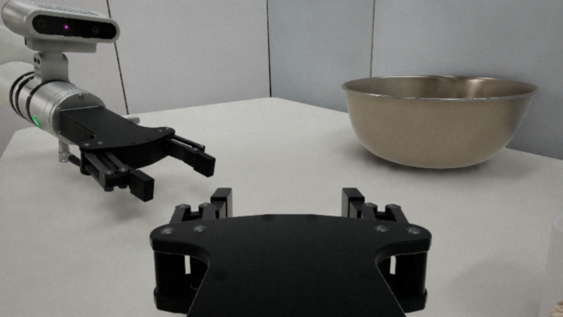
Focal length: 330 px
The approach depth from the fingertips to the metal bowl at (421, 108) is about 16.3 centimeters.
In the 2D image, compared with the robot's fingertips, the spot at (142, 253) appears lower.
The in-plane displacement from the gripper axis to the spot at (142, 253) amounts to 10.8 centimeters left and 5.8 centimeters down.
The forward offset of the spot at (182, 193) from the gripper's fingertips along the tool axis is 17.1 centimeters.
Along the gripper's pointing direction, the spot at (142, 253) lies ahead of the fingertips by 6.6 centimeters.
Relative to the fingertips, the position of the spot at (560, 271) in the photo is lower.
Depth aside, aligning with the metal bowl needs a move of 13.5 centimeters right and 4.8 centimeters up.
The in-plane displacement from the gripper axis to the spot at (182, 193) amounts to 10.8 centimeters left and 4.1 centimeters down.
